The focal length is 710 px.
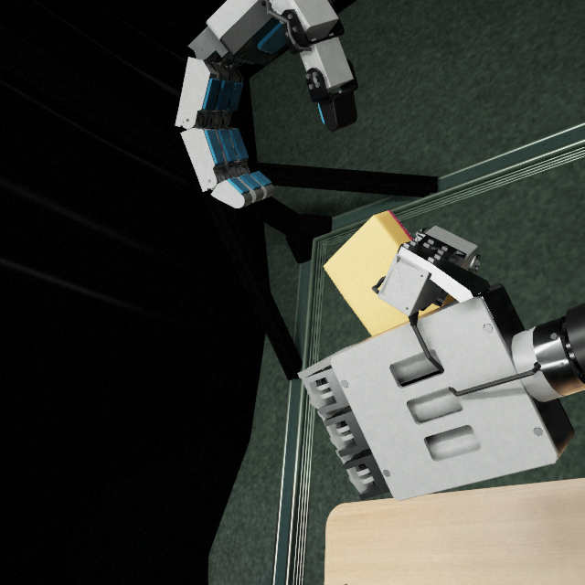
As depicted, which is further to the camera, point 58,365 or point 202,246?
point 202,246

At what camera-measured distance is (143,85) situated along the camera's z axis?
2.030 metres

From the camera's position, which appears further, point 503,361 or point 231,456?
point 231,456

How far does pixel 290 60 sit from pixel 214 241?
808 millimetres

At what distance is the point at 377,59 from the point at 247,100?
55.5 cm

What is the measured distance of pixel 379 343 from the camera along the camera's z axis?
43.4 cm

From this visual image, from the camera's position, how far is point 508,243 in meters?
1.523

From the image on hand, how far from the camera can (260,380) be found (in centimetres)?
191.4

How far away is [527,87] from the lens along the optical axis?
1643 millimetres

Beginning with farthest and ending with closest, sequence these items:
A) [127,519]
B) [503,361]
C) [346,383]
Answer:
[127,519]
[346,383]
[503,361]

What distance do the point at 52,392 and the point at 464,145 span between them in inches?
43.37

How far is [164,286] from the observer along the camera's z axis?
1765 millimetres

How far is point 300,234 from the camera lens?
1860 mm

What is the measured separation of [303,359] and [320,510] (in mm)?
359

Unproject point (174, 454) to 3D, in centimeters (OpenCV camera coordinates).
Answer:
(-28.5, 39.1, 171.8)

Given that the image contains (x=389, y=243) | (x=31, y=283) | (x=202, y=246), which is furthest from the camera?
(x=202, y=246)

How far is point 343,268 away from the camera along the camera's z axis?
0.575m

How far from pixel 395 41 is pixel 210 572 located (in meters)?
1.527

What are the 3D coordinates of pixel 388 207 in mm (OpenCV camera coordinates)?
(236, -207, 1742)

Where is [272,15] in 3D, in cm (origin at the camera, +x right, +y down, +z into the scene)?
(-1.5, -21.4, 54.9)

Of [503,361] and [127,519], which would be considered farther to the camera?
[127,519]

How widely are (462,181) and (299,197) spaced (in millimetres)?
599

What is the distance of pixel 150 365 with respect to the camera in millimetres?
1718
